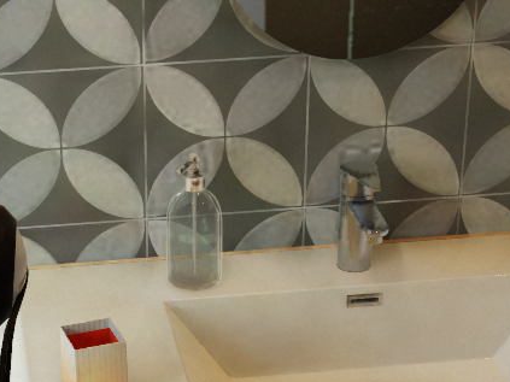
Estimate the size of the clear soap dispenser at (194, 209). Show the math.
True size ≈ 18.7 cm
Opposite edges: (194, 153), (194, 290)
Size in the image = 290 − 153 = 137 px
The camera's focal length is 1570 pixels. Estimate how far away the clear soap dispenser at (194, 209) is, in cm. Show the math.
Distance from the camera = focal length × true size ÷ size in the image = 1570 × 18.7 ÷ 137 = 214.3 cm
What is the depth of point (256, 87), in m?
2.109
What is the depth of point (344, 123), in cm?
214.6
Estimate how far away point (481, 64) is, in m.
2.128
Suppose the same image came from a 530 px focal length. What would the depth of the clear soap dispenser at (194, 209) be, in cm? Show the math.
Distance from the camera = focal length × true size ÷ size in the image = 530 × 18.7 ÷ 137 = 72.3 cm
